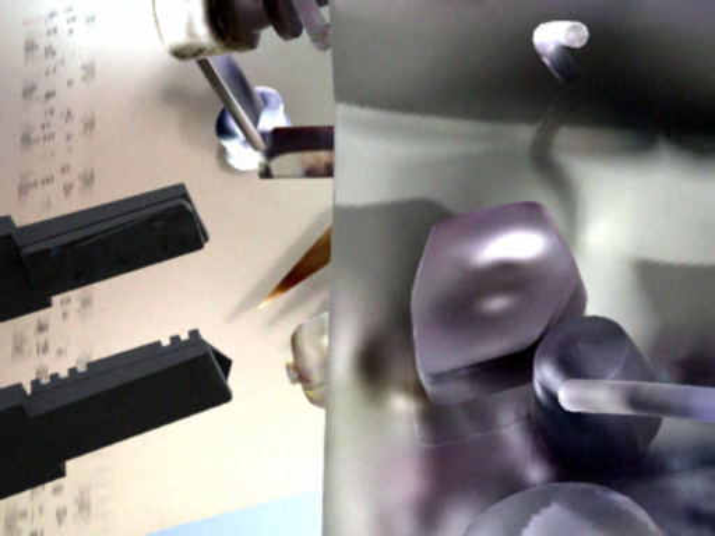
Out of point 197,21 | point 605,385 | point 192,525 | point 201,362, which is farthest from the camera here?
point 192,525

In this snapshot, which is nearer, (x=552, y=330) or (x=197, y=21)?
(x=552, y=330)

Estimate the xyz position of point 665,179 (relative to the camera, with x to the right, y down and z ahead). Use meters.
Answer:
(0.043, -0.012, 0.353)

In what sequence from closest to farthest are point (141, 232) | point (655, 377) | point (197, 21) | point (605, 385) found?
point (605, 385)
point (655, 377)
point (197, 21)
point (141, 232)

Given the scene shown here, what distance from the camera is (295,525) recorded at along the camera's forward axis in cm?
65.2

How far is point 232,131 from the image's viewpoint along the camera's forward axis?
0.75 meters

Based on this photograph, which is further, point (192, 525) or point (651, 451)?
point (192, 525)

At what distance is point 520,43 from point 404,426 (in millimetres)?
72

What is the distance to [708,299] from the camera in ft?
1.10

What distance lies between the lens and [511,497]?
0.32 m

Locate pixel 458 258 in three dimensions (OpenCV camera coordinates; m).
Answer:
(0.014, -0.001, 0.346)

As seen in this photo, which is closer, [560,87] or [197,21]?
[560,87]

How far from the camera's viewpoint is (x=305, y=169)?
49.5 cm

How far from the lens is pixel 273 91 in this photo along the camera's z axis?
75.7cm

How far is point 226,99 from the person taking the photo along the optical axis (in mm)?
483

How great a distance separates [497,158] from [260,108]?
0.14 meters

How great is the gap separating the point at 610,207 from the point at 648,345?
0.088 ft

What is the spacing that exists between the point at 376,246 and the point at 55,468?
6.97 inches

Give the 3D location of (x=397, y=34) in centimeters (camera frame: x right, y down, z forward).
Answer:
(0.6, -3.6, 39.4)

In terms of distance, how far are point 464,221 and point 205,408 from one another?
0.586 ft

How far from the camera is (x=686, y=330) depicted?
334 millimetres

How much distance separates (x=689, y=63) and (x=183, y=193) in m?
0.20

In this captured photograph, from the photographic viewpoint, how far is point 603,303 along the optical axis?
0.34m
